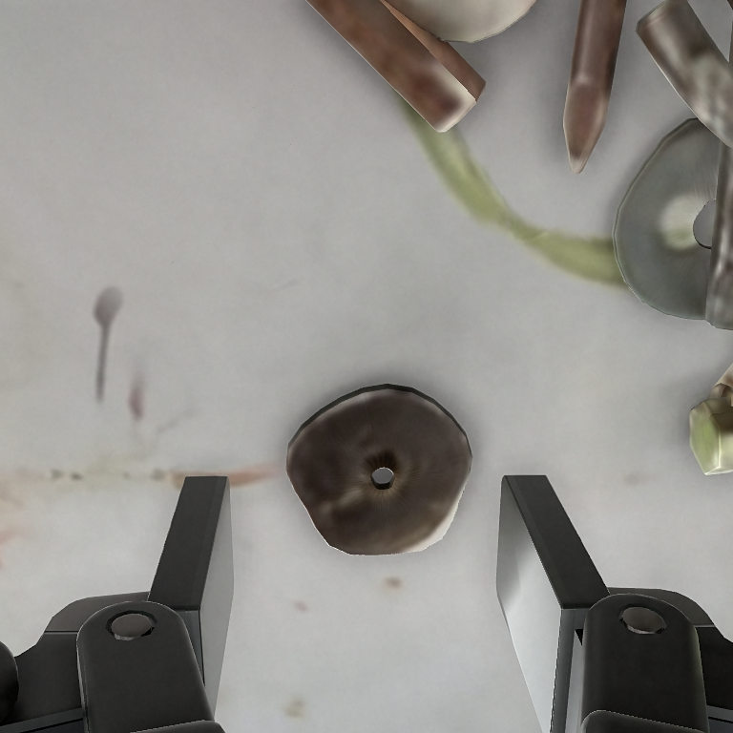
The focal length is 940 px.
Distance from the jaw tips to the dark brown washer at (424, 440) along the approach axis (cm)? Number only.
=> 1.7
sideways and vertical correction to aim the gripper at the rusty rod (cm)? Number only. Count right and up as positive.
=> [0.2, 7.6]
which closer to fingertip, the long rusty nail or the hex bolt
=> hex bolt
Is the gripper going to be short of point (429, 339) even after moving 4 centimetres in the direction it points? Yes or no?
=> No.
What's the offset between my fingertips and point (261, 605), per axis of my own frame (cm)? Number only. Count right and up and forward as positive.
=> [-1.8, -2.9, 2.0]
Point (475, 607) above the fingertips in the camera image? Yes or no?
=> No.
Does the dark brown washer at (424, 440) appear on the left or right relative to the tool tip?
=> right
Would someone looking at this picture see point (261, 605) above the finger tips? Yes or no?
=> No.
